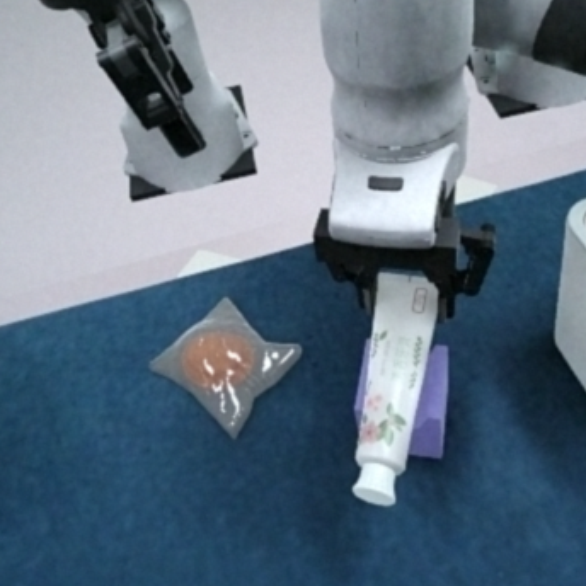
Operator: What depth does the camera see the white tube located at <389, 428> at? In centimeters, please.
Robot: 51.8
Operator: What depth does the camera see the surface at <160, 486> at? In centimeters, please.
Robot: 64.9
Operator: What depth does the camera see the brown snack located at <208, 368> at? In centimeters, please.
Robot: 68.4
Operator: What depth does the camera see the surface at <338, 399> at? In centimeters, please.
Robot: 67.5
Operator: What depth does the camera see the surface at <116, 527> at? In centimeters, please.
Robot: 63.2
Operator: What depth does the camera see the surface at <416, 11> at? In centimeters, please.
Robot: 34.2
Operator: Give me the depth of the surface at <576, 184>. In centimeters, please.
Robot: 80.0
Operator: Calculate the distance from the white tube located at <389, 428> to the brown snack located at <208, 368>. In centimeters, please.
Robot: 22.7
